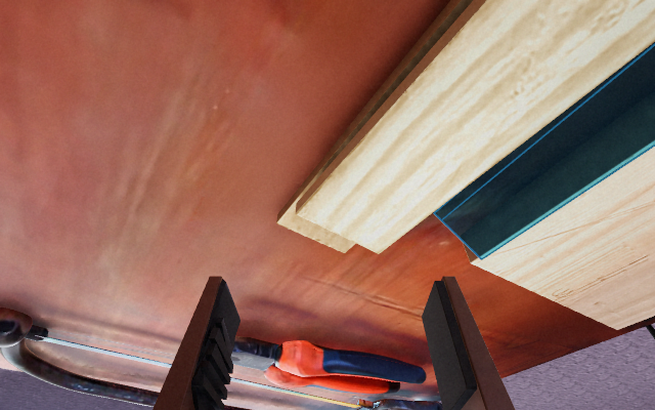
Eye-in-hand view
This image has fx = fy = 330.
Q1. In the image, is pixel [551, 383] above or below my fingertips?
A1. below

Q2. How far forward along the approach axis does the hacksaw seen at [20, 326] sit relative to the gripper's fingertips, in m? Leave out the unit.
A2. 0.050

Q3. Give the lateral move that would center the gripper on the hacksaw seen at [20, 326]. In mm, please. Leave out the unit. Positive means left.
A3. 224

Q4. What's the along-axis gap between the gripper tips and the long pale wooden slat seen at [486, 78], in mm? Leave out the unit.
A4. 31

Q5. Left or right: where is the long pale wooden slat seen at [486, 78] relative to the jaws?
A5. right

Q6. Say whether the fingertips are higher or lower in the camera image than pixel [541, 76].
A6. lower

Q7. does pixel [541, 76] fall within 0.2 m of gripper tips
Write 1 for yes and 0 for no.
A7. 1

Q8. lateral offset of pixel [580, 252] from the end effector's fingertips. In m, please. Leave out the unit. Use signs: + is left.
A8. -0.124

